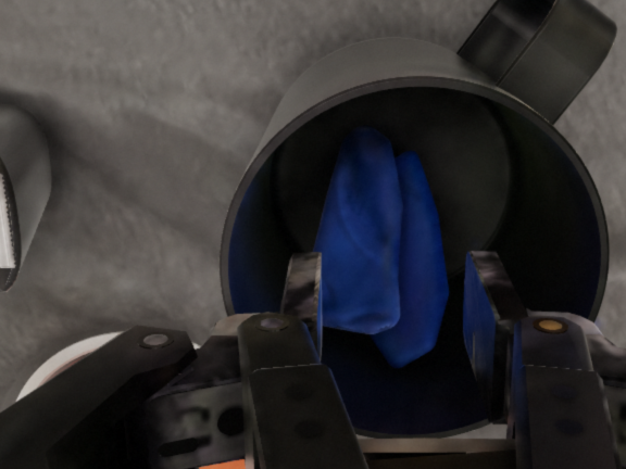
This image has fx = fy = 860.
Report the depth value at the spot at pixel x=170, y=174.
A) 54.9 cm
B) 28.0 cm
B)
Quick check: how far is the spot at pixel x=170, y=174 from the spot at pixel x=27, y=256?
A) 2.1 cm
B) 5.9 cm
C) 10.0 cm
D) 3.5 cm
B)
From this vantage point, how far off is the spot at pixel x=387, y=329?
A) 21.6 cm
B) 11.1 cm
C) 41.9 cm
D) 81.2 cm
A)
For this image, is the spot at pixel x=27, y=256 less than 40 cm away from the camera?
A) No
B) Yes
B)
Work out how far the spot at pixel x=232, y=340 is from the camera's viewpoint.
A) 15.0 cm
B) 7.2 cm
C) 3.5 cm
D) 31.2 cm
A)
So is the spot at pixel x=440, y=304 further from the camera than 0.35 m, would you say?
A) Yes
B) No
B)
